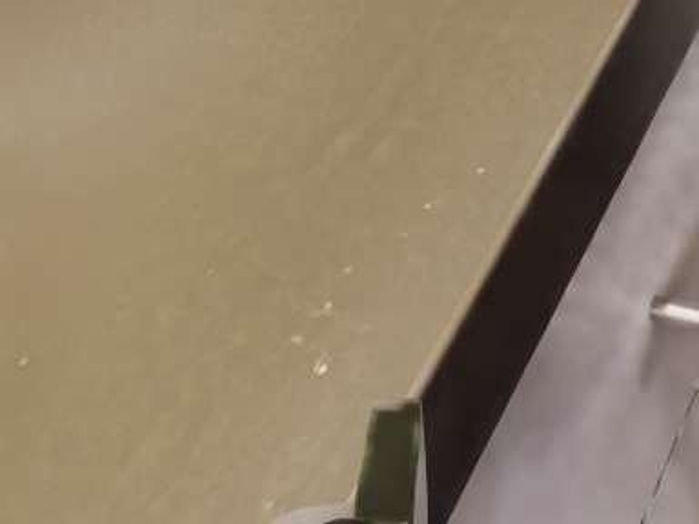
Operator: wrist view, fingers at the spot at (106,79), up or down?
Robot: Up.
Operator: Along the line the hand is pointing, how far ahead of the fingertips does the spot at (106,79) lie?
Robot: 184 mm.
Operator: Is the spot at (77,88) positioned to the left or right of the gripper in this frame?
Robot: Left.
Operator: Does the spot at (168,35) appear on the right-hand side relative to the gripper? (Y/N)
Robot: N.
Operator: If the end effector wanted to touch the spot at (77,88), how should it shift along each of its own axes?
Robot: Left: 165 mm, up: 29 mm and forward: 185 mm.
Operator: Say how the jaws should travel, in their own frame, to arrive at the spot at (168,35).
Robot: Left: 136 mm, up: 45 mm and forward: 193 mm.
